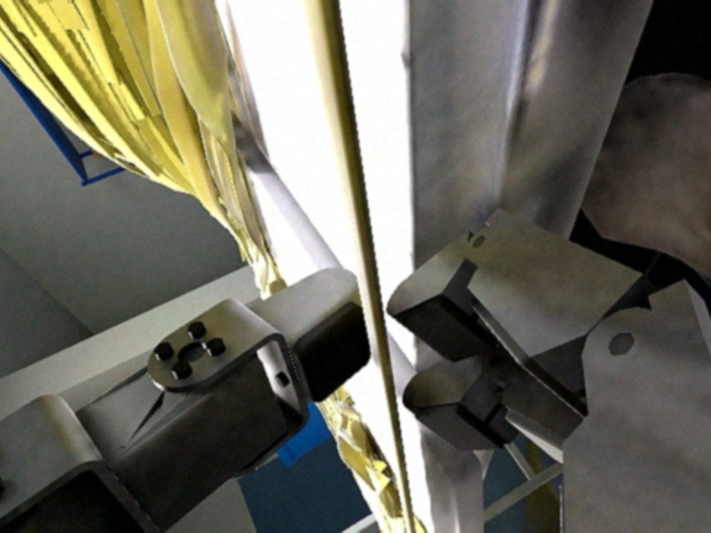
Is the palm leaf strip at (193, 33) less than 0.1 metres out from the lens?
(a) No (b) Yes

(a)

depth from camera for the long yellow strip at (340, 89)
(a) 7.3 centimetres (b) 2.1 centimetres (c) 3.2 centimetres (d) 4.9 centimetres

(a)

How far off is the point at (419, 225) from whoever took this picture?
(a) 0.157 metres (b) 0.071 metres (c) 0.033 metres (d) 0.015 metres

(a)

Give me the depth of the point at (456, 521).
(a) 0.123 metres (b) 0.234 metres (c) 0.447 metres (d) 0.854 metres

(b)

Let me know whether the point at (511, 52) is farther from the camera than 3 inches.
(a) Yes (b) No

(a)

